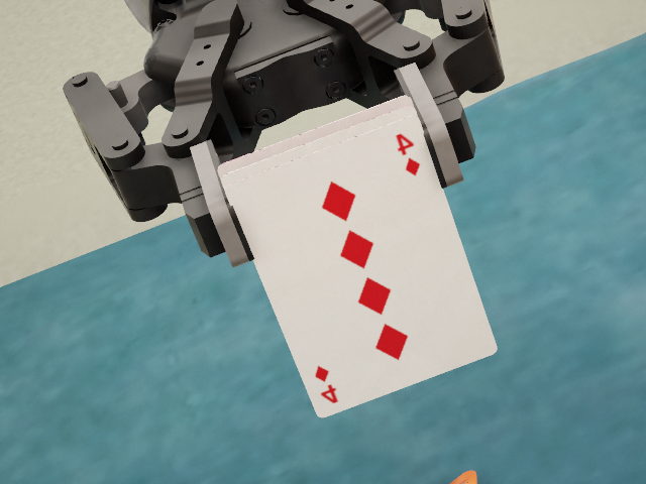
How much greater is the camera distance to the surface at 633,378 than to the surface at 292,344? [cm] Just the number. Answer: 24.2
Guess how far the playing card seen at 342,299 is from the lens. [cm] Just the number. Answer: 61.5
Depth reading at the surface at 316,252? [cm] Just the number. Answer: 60.5
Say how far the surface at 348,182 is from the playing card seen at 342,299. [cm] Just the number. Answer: 3.9
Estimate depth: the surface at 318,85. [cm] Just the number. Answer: 65.4
